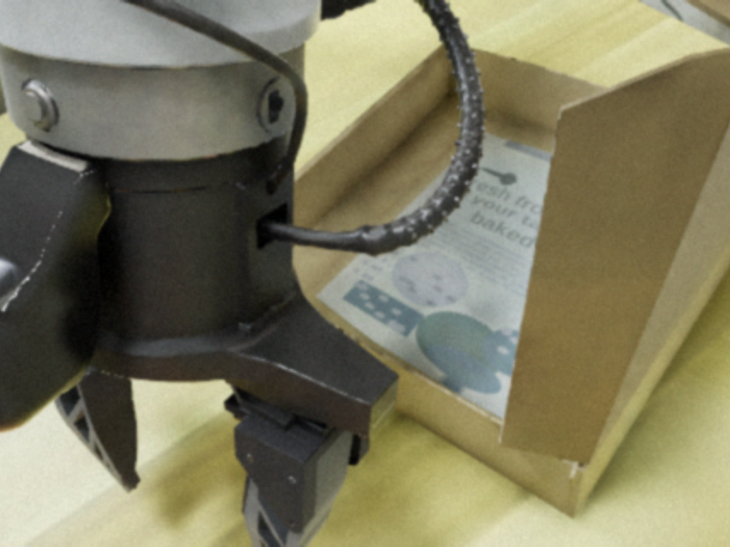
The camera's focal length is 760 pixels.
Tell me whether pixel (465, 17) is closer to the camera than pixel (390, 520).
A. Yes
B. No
B

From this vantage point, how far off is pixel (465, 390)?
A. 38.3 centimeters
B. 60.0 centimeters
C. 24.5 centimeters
A

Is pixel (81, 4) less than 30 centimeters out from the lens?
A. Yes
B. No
A

